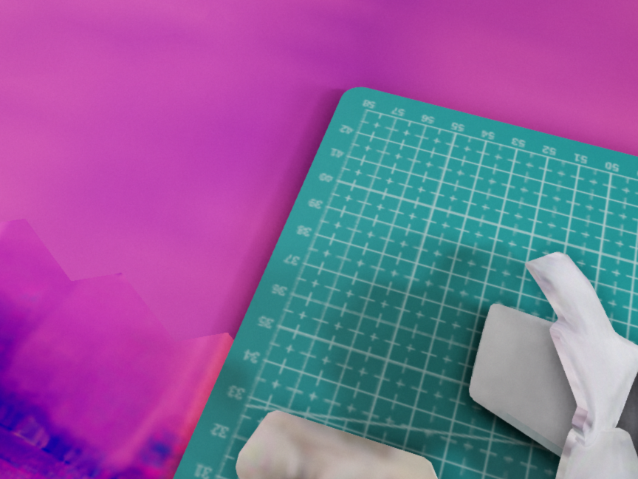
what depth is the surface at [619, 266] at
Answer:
roughly 15.7 cm
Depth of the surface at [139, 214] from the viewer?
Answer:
roughly 18.1 cm
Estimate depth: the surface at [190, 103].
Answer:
roughly 20.4 cm
